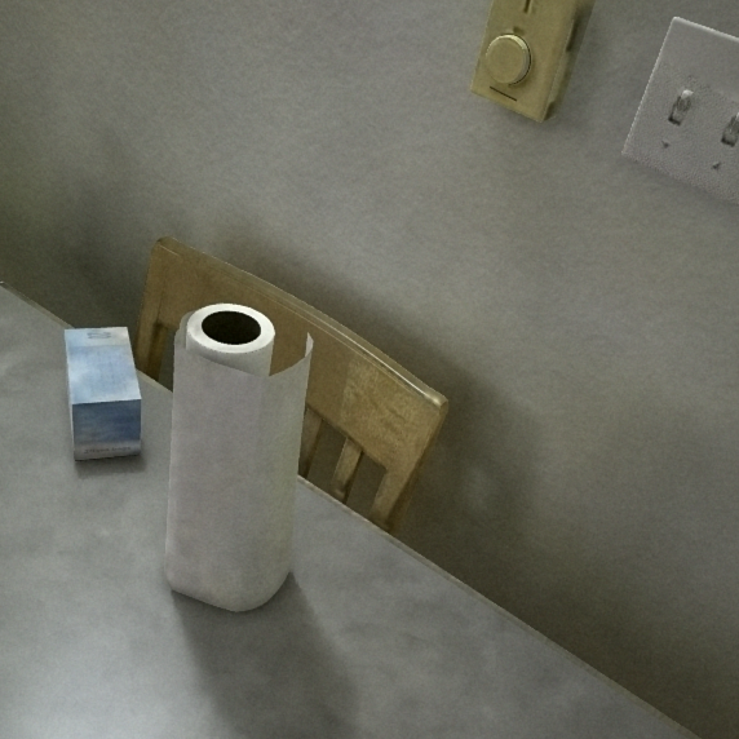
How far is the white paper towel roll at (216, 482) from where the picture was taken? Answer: It's roughly 26.4 in from the lens.
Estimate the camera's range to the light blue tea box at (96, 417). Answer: Its depth is about 33.3 in.
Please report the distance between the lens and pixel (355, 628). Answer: Around 30.4 in.
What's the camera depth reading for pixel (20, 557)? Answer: Close to 30.3 in.
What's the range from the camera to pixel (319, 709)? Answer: That's 27.6 in.
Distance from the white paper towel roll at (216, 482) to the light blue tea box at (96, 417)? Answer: My estimate is 9.3 in.
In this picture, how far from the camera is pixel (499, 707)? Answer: Roughly 28.8 in from the viewpoint.
